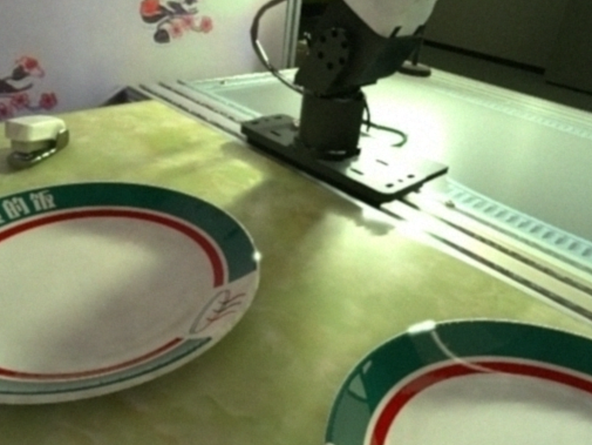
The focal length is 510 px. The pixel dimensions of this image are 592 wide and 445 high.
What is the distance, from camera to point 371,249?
38.5cm

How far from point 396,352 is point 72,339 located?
0.17m

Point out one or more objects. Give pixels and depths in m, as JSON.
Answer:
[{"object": "white plate", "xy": [20, 269], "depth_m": 0.309}]

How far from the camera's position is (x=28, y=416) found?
0.23 metres

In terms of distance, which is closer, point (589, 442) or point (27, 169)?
point (589, 442)

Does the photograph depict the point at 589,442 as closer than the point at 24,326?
Yes

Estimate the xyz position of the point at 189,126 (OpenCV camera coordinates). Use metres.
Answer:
(-0.121, -0.109, 0.566)

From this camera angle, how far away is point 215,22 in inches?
28.56

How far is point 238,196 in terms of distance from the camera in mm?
434

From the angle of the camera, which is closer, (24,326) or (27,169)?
(24,326)

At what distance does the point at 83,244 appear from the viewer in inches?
13.30

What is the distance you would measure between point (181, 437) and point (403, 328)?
0.14 meters

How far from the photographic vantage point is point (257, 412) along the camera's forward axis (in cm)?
24.9

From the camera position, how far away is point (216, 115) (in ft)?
1.99

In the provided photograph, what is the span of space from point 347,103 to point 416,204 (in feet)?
0.36

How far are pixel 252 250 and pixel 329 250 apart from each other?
0.255 feet

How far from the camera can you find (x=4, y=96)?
0.57 m

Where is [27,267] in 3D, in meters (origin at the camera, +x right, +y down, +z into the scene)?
(-0.164, 0.027, 0.312)
